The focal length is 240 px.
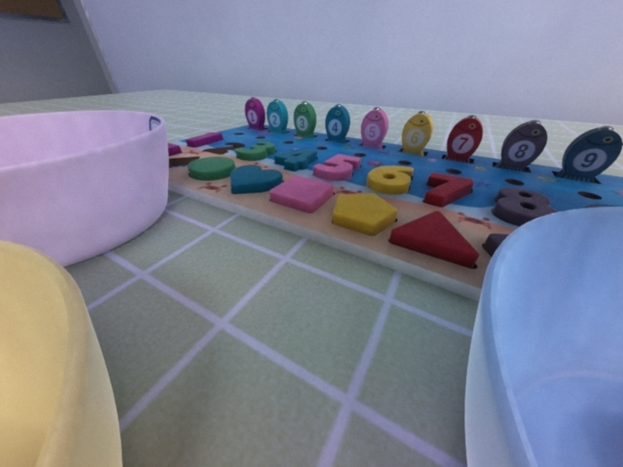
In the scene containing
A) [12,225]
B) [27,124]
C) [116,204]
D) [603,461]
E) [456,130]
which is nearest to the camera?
[603,461]

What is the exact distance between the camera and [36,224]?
0.085 metres

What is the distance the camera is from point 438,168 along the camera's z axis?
18.6 cm

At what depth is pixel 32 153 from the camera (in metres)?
0.147

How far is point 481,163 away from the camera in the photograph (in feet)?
0.639

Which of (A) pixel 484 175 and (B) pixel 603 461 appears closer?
(B) pixel 603 461

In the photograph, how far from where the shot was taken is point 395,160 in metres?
0.200

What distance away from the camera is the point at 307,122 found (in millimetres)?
252

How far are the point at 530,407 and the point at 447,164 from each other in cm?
17.3

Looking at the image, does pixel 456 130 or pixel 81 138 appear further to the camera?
pixel 456 130

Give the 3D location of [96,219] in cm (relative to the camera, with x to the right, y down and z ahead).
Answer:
(-8.9, -0.6, 9.8)

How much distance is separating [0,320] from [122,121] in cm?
15.0

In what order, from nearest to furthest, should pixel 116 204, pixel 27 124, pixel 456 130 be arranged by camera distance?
1. pixel 116 204
2. pixel 27 124
3. pixel 456 130

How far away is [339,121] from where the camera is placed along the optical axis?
0.234m

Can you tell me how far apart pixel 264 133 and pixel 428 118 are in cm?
17.3

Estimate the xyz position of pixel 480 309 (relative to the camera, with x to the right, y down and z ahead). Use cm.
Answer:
(2.4, 1.1, 3.4)

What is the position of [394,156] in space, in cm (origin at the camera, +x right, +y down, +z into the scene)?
(7.3, -6.8, 21.0)

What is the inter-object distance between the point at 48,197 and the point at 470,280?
154 millimetres

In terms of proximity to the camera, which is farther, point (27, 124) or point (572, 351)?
point (27, 124)

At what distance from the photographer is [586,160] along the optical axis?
0.524 feet

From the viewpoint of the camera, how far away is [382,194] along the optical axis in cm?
14.9

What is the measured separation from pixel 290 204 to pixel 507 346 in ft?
0.348

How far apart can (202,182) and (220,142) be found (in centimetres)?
10.3
